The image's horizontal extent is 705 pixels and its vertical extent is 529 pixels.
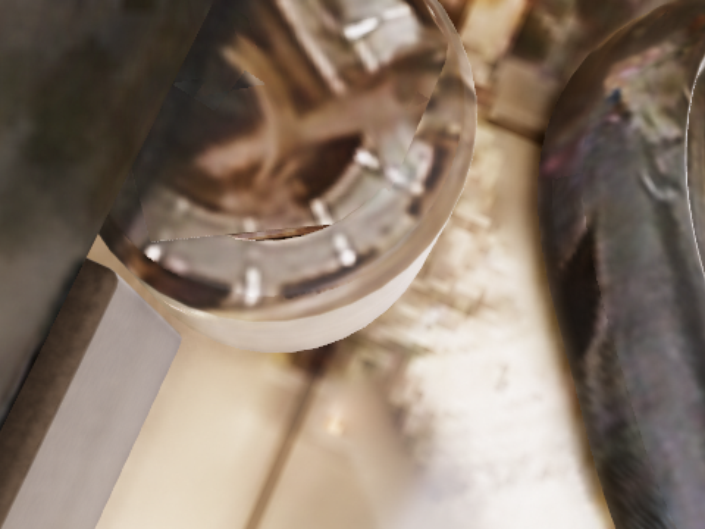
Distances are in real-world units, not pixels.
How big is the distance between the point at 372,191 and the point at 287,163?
26mm

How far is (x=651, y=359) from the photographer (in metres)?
0.36

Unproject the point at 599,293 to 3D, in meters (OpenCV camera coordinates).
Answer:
(0.083, 0.010, 0.369)

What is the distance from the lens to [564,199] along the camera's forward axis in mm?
386

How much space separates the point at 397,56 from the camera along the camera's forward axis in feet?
1.03

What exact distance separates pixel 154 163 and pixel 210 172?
16mm

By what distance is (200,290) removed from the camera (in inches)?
12.03

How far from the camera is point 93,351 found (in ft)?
0.92

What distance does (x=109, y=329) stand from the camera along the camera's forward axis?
287 mm

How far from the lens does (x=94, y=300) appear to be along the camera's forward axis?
273mm

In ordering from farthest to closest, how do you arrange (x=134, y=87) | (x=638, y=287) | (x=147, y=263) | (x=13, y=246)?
1. (x=638, y=287)
2. (x=147, y=263)
3. (x=134, y=87)
4. (x=13, y=246)

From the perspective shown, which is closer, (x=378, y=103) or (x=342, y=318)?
(x=378, y=103)

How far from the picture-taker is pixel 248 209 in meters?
0.31

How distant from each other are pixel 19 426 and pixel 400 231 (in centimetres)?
11.4

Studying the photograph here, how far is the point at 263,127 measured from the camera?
0.32m

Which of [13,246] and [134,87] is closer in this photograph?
[13,246]

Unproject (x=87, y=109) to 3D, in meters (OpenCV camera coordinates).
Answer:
(-0.060, -0.035, 0.245)

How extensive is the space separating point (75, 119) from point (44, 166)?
0.01 m

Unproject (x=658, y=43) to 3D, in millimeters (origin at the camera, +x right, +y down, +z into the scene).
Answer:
(106, -76, 380)

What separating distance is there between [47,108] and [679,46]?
0.768 feet

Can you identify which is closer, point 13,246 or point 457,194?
point 13,246

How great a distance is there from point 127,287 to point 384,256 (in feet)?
0.23

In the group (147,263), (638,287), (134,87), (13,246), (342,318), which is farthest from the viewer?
(638,287)
